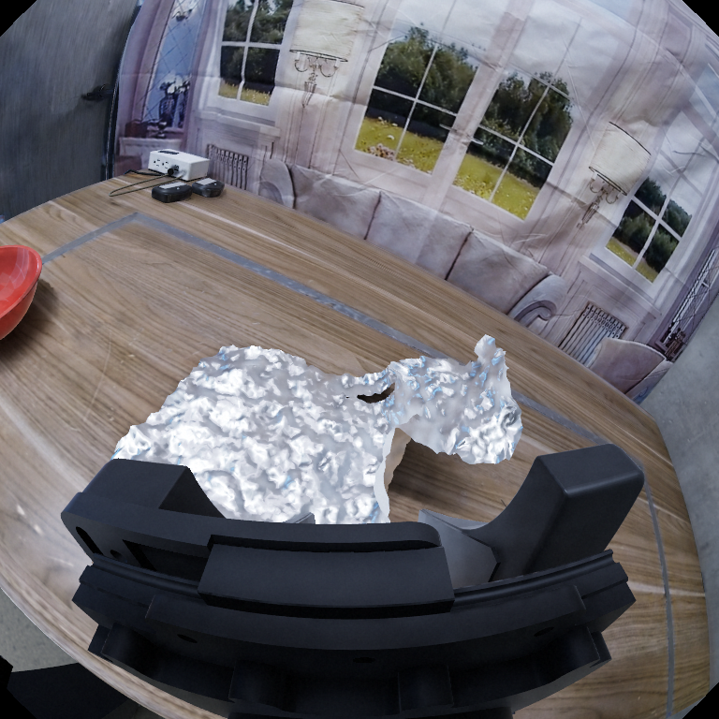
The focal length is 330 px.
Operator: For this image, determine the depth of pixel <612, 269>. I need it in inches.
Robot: 21.4 inches
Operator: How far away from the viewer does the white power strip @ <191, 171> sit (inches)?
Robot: 22.8 inches
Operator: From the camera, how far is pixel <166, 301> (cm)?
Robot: 33.5 centimeters
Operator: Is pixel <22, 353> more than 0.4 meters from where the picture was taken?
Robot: nope
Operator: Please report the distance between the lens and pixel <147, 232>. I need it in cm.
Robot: 41.5 centimeters
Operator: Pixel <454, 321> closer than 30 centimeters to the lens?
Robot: nope
